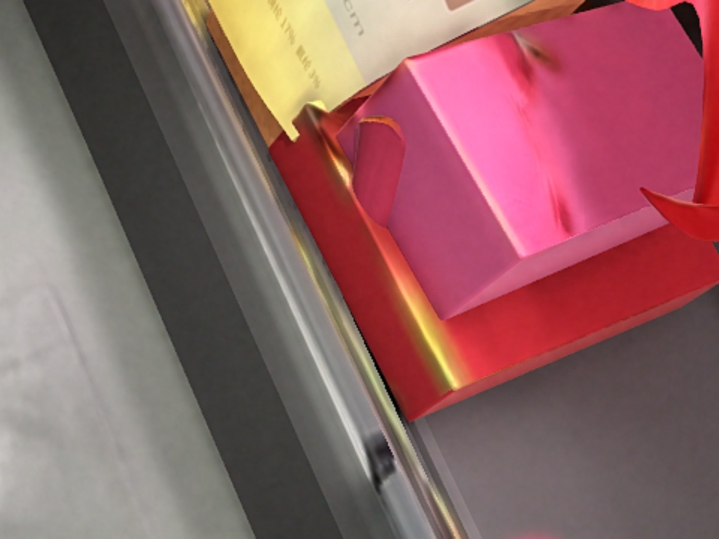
The spot at pixel (14,57) appears at a camera distance of 27.6 inches.
The spot at pixel (559,141) appears at a camera distance of 19.8 inches.
The spot at pixel (0,162) appears at a camera distance of 26.4 inches.
The red box located at (538,333) appears at a camera distance of 20.8 inches.
The spot at pixel (132,268) appears at a camera distance of 26.7 inches.
The spot at pixel (477,340) appears at a camera distance of 20.2 inches.
From where the picture was taken, the spot at pixel (438,303) is about 19.9 inches away.
The distance between the camera and the spot at pixel (513,123) comes out to 19.5 inches.
